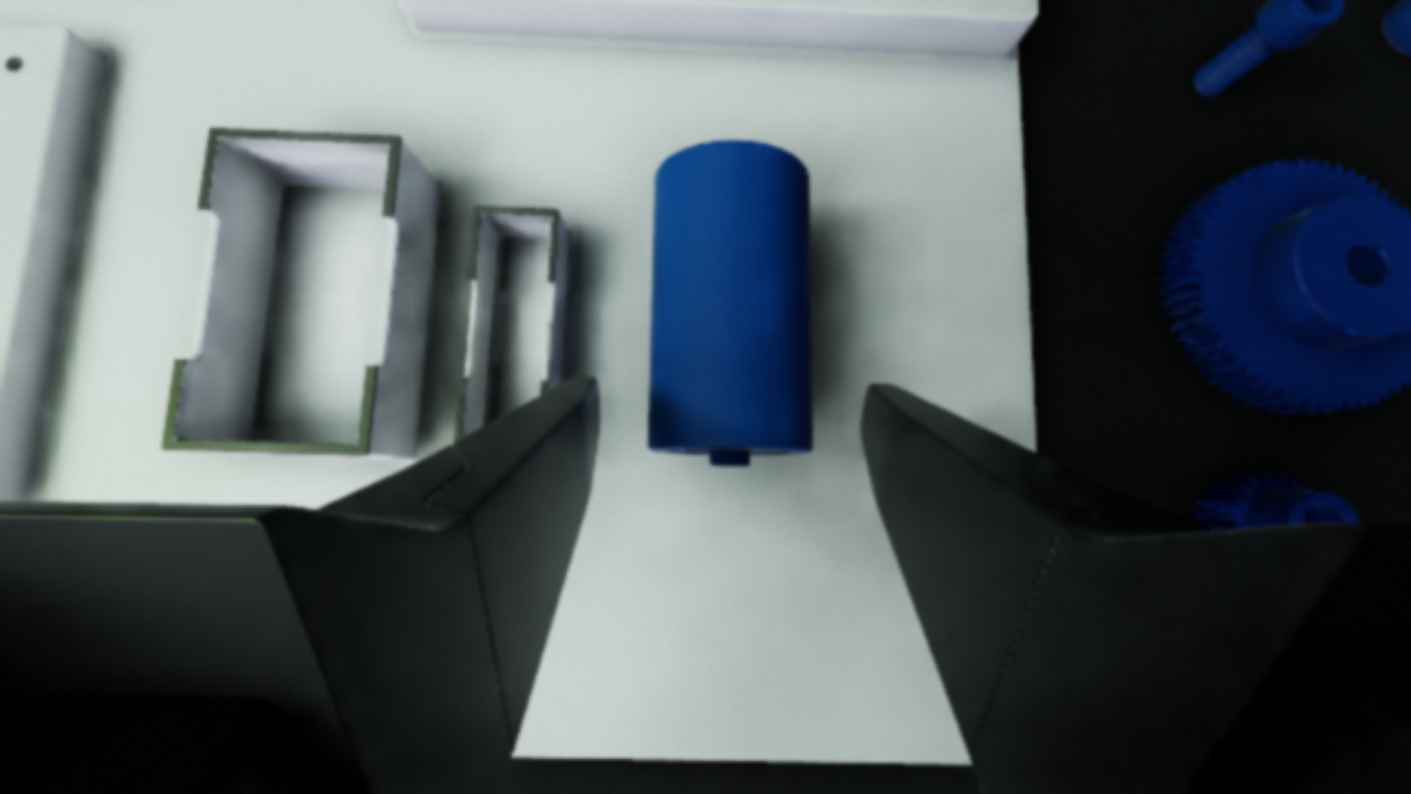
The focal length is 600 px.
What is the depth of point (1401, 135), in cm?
16.1
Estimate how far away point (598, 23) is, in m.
0.14
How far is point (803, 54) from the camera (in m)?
0.15
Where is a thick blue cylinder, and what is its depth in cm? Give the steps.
Position in the image: (713, 243)
Edge pixels: (730, 139), (730, 467)
Apparent size = 467 − 139 = 328 px
Physical size ≈ 6.2 cm
Distance from the camera = focal length × physical size ÷ apparent size = 600 × 6.2 ÷ 328 = 11.3 cm
